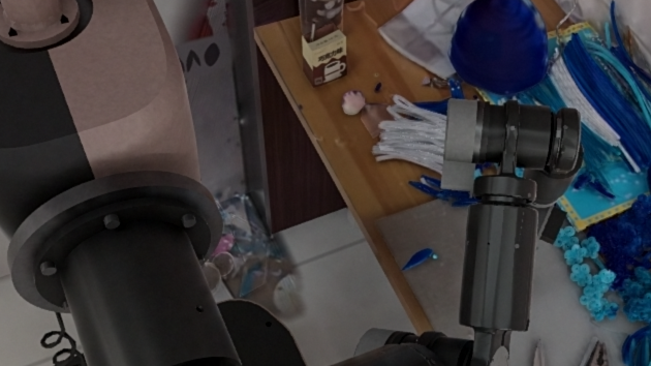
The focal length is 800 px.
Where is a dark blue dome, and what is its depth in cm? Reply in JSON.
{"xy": [495, 53], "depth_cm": 128.6}
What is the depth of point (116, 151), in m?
0.589
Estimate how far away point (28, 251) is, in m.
0.583
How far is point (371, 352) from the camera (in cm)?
65.9
